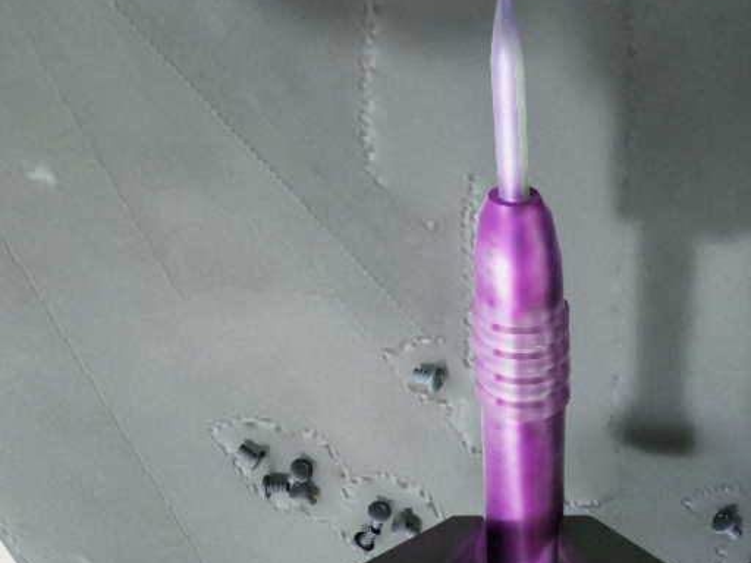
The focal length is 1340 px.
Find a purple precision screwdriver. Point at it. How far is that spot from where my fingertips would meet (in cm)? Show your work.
Where the fingertips would meet: at (532, 542), depth ≈ 16.2 cm
Purple precision screwdriver: at (522, 553), depth ≈ 15.5 cm
Ahead = object depth - fingertip depth = 15.5 - 16.2 = -0.7 cm
Right of the fingertips ≈ -0.1 cm
Down from the fingertips ≈ 0.0 cm
Distance = sqrt(ahead^2 + right^2 + down^2) = sqrt((-0.7)^2 + (-0.1)^2 + 0.0^2) = 0.7 cm
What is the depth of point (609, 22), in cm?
18.0
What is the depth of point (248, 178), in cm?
21.0
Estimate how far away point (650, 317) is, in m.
0.206
